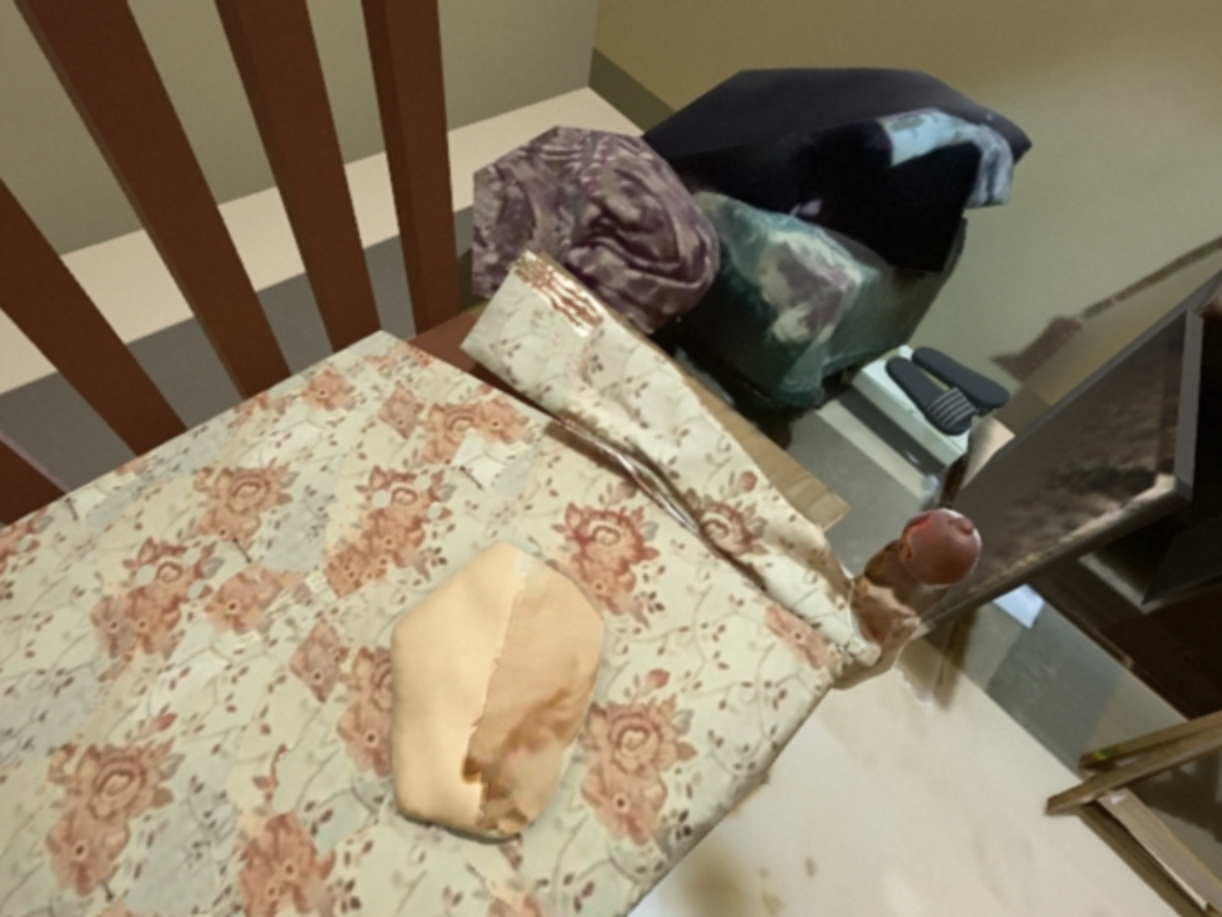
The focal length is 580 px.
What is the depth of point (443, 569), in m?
0.496
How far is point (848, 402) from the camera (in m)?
1.355
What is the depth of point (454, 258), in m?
0.700
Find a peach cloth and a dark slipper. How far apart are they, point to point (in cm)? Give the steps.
Peach cloth: pixel (525, 692), depth ~ 43.0 cm
Dark slipper: pixel (939, 404), depth ~ 120.6 cm
Difference across the image ~ 81.6 cm
Depth difference = 120.6 - 43.0 = 77.6 cm
Straight-line distance = sqrt(difference across the image**2 + depth difference**2) = sqrt(81.6**2 + 77.6**2) = 112.6 cm
